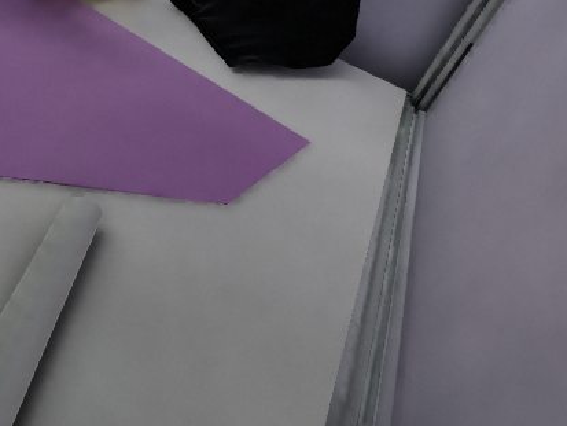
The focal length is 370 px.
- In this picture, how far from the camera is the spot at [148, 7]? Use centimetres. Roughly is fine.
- Somewhere near 51 centimetres.
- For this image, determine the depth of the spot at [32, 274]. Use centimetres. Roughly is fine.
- About 16 centimetres.
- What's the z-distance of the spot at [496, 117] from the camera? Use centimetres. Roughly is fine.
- Maybe 35 centimetres.
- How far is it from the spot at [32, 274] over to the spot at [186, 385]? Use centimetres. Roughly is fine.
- Best guess: 9 centimetres.
